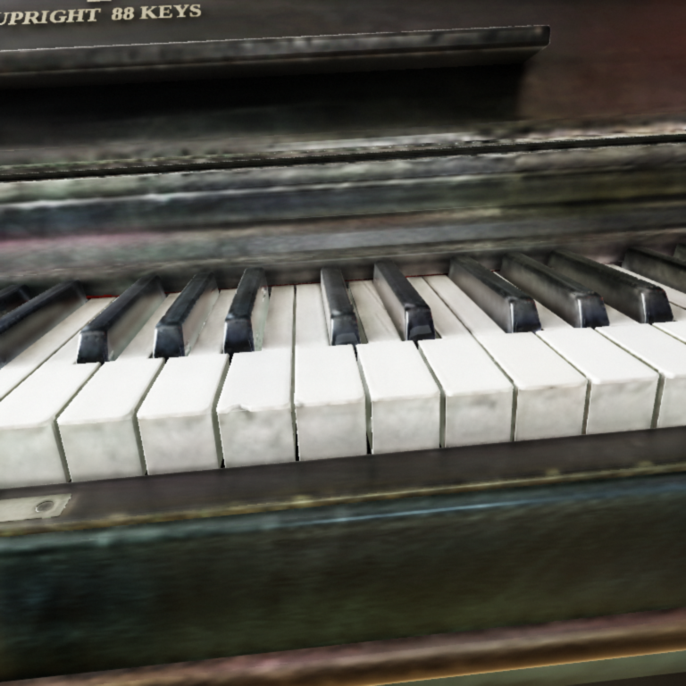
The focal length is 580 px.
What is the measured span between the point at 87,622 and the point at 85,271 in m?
0.19

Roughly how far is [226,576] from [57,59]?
0.24 metres

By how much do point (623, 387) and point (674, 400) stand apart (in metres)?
0.02

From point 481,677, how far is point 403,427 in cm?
8.8

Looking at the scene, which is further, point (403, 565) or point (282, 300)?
point (282, 300)

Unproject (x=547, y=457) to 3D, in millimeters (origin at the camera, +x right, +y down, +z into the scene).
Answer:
(62, 35, 175)

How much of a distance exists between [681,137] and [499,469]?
0.27 meters

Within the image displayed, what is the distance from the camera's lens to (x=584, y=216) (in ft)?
1.03

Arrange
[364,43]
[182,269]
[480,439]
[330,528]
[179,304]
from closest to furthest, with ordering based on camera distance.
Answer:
[330,528]
[480,439]
[179,304]
[364,43]
[182,269]

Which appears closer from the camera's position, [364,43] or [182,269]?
[364,43]

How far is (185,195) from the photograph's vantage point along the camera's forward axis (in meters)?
0.30

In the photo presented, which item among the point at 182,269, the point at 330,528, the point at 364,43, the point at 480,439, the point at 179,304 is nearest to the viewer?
the point at 330,528

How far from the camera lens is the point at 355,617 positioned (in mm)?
175

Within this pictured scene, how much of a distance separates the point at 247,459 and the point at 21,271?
197 mm

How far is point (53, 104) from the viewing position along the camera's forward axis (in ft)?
0.96

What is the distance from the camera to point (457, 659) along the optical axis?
0.18 meters

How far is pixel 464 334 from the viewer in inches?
8.87

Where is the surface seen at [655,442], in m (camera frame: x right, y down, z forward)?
(0.097, 0.031, 0.179)

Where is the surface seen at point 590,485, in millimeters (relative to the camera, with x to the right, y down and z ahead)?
(72, 41, 167)

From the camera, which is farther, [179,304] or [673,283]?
[673,283]

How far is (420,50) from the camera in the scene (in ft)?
0.91

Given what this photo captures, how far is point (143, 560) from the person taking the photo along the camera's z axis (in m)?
0.16

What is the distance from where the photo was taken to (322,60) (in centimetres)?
28.0
